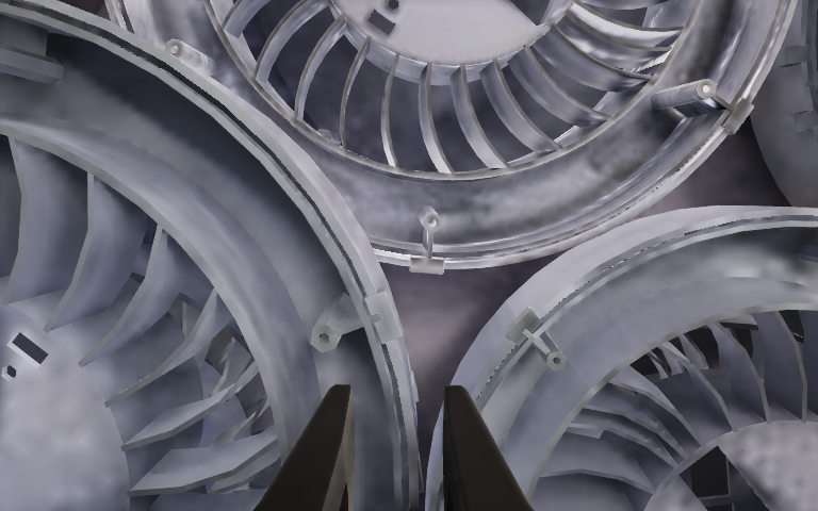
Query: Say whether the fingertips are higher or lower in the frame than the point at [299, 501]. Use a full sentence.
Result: In the frame, the fingertips appear higher than the point at [299, 501].
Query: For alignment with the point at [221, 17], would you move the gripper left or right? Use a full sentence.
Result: Horizontally, the point at [221, 17] is offset from the gripper to the left.
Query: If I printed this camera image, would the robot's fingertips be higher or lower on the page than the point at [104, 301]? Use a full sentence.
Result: The robot's fingertips are lower in the camera image.
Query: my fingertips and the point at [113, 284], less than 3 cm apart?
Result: Nope.
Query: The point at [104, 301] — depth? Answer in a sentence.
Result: The camera's distance to the point at [104, 301] comes out to 13.4 cm.
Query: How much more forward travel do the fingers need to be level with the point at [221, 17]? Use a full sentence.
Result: The forward offset of the point at [221, 17] from the gripper's fingertips along the approach axis is 9.0 cm.
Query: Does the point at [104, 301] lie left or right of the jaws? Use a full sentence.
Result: To bring the tool in line with the point at [104, 301], nudge it left.
